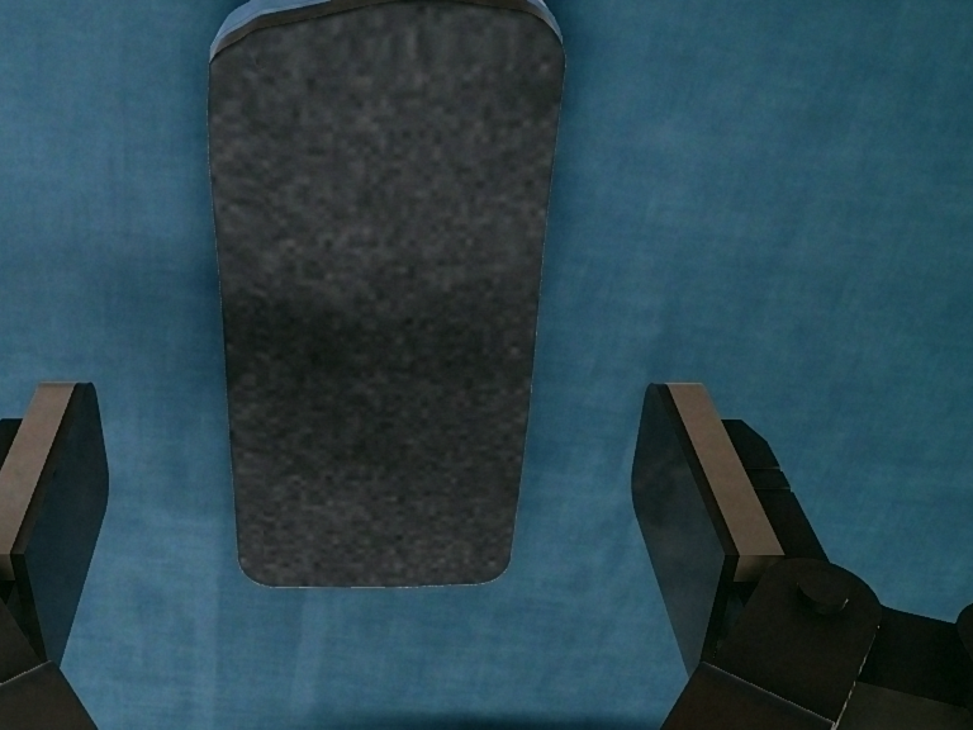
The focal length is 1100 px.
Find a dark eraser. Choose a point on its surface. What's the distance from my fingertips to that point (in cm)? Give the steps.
Where the fingertips would meet: pixel (369, 421), depth ≈ 16.2 cm
Dark eraser: pixel (402, 250), depth ≈ 17.8 cm
Ahead = object depth - fingertip depth = 17.8 - 16.2 = 1.6 cm
Right of the fingertips ≈ 0.5 cm
Down from the fingertips ≈ -2.7 cm
Distance = sqrt(ahead^2 + right^2 + down^2) = sqrt(1.6^2 + 0.5^2 + (-2.7)^2) = 3.2 cm
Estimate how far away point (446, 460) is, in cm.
20.1
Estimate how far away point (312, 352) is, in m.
0.189
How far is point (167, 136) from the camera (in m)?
0.193
